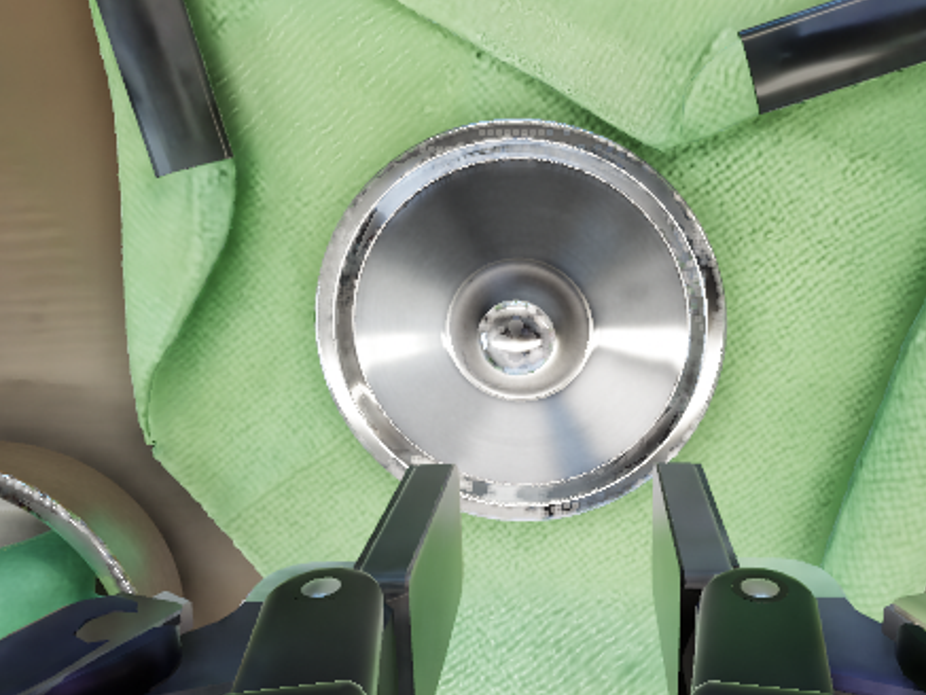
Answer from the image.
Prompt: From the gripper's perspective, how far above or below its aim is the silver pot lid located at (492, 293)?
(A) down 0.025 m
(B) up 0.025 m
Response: B

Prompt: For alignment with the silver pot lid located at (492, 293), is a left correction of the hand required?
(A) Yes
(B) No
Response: A

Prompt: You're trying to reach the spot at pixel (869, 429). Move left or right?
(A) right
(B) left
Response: A

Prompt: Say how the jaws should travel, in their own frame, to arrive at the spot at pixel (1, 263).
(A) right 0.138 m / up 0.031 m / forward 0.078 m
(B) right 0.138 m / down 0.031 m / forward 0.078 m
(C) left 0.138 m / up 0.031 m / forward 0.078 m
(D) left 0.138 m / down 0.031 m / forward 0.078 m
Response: C

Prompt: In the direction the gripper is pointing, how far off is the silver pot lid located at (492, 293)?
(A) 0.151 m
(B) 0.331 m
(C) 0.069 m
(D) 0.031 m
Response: C

